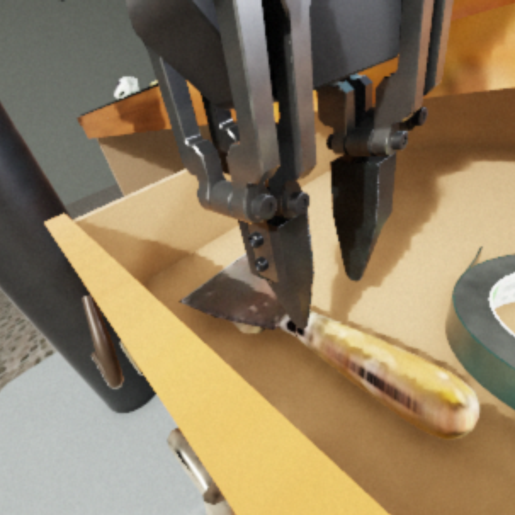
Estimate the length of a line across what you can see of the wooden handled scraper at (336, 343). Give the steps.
Actual size ≈ 16.4 cm
Edges: (211, 277), (477, 417)
Apparent size = √((477 − 211)² + (417 − 277)²) = 301 px
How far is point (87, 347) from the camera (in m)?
0.44
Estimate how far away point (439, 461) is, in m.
0.11
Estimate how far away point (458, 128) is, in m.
0.33
